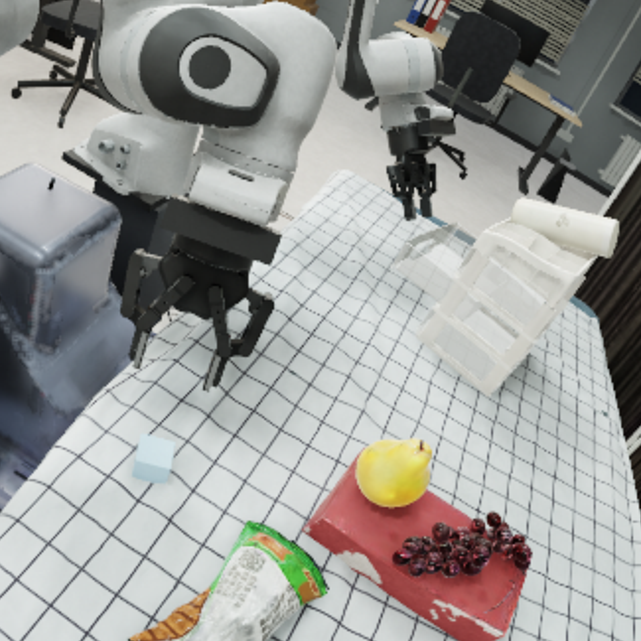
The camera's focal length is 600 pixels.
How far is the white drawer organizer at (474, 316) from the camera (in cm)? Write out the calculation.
True size ≈ 25.1 cm
Edges: (428, 347), (524, 226)
Apparent size = sqrt((524 - 428)^2 + (347 - 226)^2) = 154 px
Depth = focal length * true size / apparent size = 600 * 25.1 / 154 = 97.8 cm
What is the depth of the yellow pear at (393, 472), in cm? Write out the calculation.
True size ≈ 7.2 cm
Edges: (357, 472), (429, 472)
Apparent size = 429 - 357 = 72 px
Depth = focal length * true size / apparent size = 600 * 7.2 / 72 = 60.0 cm
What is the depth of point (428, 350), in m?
0.950
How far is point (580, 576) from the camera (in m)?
0.694
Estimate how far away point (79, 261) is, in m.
0.766
